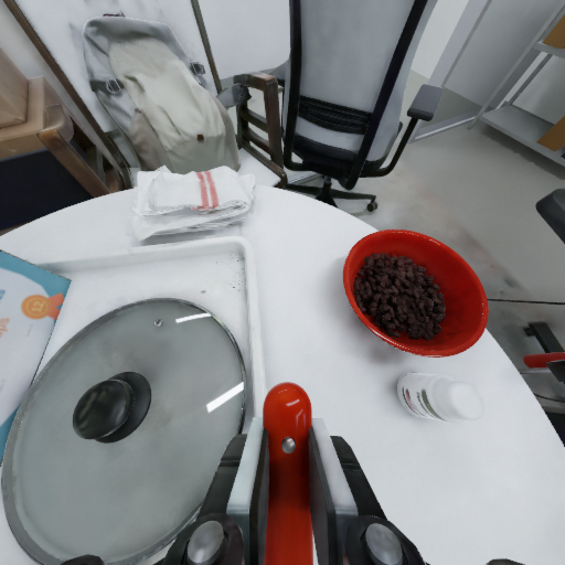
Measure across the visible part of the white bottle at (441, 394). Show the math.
Physical size: about 4.2 cm
Edges: (437, 420), (444, 375)
Apparent size = sqrt((444 - 437)^2 + (420 - 375)^2) = 46 px
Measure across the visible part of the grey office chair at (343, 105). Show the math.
Physical size: about 58.5 cm
Edges: (281, 105), (438, 105)
Apparent size = 438 - 281 = 157 px
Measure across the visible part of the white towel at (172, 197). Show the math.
Physical size: about 18.0 cm
Edges: (132, 208), (238, 180)
Apparent size = sqrt((238 - 132)^2 + (208 - 180)^2) = 110 px
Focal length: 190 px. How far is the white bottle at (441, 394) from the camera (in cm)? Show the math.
Depth = focal length * physical size / apparent size = 190 * 4.2 / 46 = 17.3 cm
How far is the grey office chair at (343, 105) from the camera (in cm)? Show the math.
Depth = focal length * physical size / apparent size = 190 * 58.5 / 157 = 70.8 cm
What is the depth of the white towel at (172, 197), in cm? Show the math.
Depth = focal length * physical size / apparent size = 190 * 18.0 / 110 = 31.1 cm
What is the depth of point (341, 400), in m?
0.23
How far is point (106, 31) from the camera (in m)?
0.49
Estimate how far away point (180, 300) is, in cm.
26.2
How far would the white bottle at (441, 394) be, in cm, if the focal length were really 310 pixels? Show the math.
Depth = focal length * physical size / apparent size = 310 * 4.2 / 46 = 28.3 cm
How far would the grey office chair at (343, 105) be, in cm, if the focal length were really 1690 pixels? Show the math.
Depth = focal length * physical size / apparent size = 1690 * 58.5 / 157 = 629.7 cm
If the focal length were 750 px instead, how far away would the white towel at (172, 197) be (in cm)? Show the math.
Depth = focal length * physical size / apparent size = 750 * 18.0 / 110 = 122.7 cm
